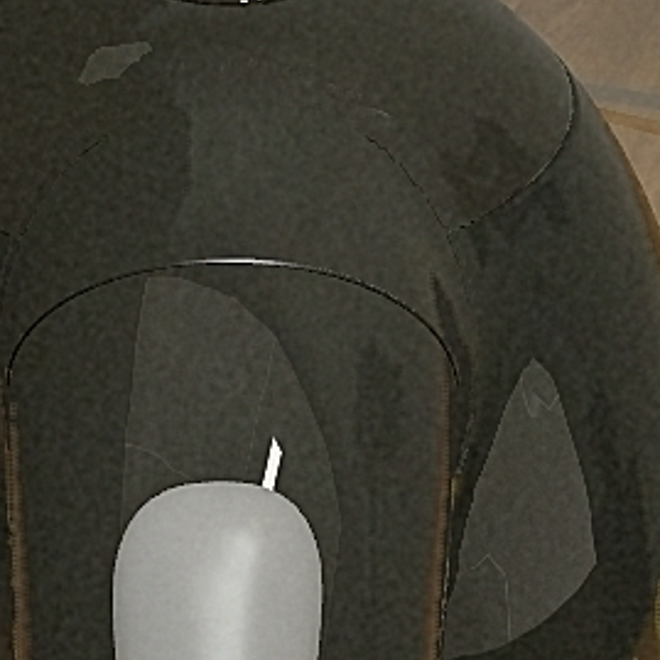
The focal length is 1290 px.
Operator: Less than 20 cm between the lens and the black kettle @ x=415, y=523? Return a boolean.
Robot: true
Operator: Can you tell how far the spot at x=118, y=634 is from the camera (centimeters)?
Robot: around 10.0 cm
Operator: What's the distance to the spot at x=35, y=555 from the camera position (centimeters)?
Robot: around 10.9 cm
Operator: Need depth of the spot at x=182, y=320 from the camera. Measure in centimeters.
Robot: around 11.5 cm
